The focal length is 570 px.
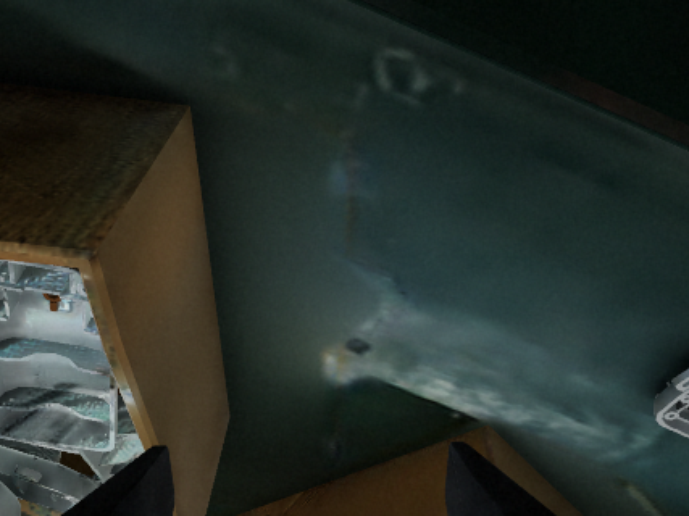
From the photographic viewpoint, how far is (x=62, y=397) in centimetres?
19.0

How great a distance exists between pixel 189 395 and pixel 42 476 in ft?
0.298

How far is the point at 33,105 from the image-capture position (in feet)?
0.519

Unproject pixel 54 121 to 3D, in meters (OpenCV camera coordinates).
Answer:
(-0.080, -0.038, 0.153)

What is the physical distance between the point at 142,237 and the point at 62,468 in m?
0.149

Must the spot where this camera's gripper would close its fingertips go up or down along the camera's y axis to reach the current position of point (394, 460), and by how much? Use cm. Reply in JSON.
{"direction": "down", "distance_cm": 6.0}

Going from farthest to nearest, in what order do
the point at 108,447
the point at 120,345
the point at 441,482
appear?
the point at 441,482
the point at 108,447
the point at 120,345

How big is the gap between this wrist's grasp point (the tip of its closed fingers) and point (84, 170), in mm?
89

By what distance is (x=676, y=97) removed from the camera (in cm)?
92.2

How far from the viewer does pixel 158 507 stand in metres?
0.100

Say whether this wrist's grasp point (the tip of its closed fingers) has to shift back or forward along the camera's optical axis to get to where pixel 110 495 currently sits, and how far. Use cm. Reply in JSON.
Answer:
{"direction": "back", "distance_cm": 2.7}

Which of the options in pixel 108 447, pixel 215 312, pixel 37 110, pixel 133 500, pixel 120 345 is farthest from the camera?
pixel 215 312

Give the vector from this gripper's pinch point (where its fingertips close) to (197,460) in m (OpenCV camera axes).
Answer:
(-0.049, 0.036, 0.102)

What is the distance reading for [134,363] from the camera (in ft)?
0.459

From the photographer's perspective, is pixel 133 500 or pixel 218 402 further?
pixel 218 402

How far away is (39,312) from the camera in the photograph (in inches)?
6.63

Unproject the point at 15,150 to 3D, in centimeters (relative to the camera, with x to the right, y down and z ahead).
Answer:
(-8.3, -2.7, 14.0)

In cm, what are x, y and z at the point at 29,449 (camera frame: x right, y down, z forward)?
(-14.6, 8.9, 25.7)

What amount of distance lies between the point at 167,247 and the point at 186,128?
37 mm

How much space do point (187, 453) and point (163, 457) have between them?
101mm

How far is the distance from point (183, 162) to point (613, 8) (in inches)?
34.34

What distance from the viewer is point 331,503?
0.291 metres

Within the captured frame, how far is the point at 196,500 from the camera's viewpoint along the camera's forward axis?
215mm

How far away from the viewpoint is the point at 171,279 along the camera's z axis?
0.164 m

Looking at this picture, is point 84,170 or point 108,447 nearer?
point 84,170

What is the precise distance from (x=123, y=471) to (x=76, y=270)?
70 mm

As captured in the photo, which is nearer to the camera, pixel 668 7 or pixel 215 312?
pixel 215 312
